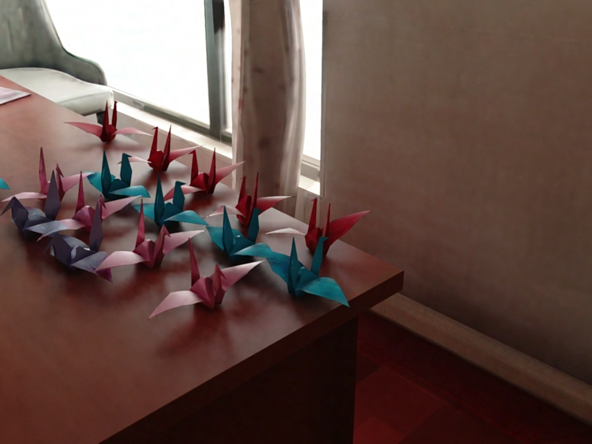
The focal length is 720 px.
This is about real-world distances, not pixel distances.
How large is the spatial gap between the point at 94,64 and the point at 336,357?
1.702m

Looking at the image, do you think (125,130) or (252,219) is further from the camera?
(125,130)

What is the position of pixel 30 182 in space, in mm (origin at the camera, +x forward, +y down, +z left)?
(913, -50, 338)

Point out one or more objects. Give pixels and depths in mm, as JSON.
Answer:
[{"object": "red origami crane", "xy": [99, 130], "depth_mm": 1047}, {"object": "teal origami crane", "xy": [113, 187], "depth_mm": 858}, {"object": "pink origami crane", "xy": [159, 247], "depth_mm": 704}]

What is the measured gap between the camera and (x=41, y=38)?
2.296 meters

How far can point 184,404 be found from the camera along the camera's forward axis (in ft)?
1.817

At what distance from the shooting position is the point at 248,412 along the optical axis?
2.204 ft

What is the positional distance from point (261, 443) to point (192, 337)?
15.7 centimetres

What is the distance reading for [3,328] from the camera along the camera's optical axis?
24.76 inches

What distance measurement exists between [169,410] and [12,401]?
0.119m

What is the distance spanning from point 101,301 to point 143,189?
8.28 inches

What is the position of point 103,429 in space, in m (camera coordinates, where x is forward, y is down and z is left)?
(0.517, 0.149, 0.139)

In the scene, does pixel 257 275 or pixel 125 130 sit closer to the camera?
pixel 257 275

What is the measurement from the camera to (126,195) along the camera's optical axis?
34.55 inches

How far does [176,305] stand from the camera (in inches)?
24.39

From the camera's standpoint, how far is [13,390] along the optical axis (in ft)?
1.821

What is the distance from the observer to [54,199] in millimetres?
785

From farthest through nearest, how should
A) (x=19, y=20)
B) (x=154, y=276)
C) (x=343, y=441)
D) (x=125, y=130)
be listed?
(x=19, y=20), (x=125, y=130), (x=343, y=441), (x=154, y=276)
